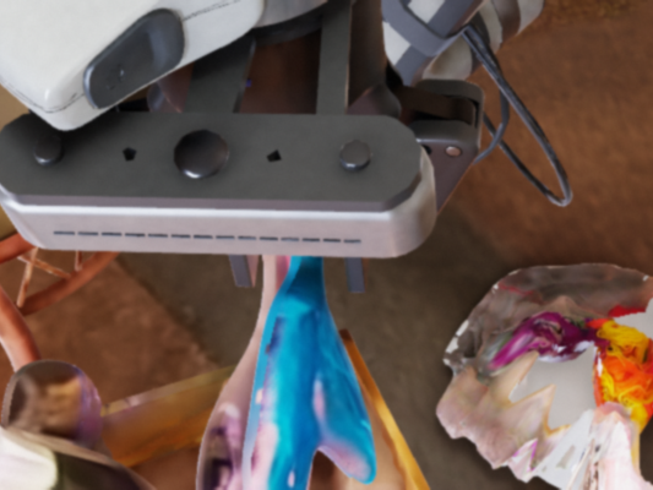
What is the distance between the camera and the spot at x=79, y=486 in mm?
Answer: 615
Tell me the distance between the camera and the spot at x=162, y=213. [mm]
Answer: 449
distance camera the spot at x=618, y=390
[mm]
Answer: 1258
